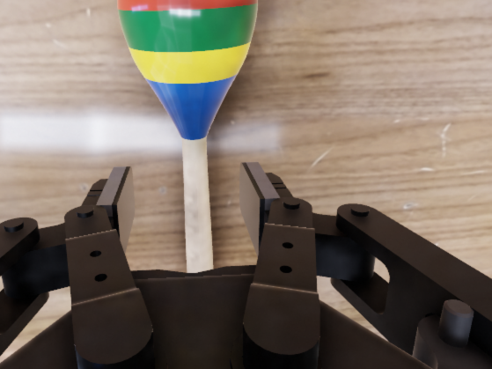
- end effector to the surface at (452, 101) axial: 68mm
- the surface at (251, 73) alignment move from the tool axis: 37mm to the right and 38mm up
- distance camera to the surface at (357, 153): 227mm
- lateral move to align with the surface at (452, 101): 153mm to the right
- gripper approach distance the surface at (251, 73): 69mm
- lateral correction for the surface at (357, 153): right
